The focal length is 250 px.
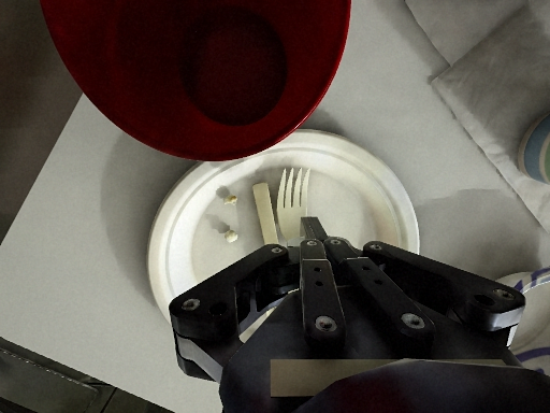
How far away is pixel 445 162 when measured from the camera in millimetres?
204

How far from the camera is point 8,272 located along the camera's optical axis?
21.2 cm

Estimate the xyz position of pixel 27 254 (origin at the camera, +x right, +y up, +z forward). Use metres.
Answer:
(-0.205, -0.040, 0.208)

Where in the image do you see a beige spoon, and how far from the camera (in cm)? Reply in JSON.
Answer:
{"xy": [269, 230], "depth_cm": 20.0}

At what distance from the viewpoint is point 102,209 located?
0.200 meters

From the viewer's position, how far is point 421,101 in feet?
0.617

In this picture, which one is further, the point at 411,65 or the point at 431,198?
the point at 431,198

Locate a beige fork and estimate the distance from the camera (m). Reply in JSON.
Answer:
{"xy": [293, 221], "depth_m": 0.204}

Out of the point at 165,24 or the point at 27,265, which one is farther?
the point at 27,265

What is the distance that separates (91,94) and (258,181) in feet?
0.424

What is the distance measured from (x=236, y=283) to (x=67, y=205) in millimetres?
182

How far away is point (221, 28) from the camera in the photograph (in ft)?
0.528

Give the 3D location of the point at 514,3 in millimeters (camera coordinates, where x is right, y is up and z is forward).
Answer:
(161, 137, 170)

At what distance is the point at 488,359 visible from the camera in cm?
6.5

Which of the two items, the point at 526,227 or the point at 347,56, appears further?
the point at 526,227

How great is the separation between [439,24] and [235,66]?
14.1cm

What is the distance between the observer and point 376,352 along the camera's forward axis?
0.070 m

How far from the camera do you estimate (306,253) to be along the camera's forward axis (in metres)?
0.117

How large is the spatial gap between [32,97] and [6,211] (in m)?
0.440
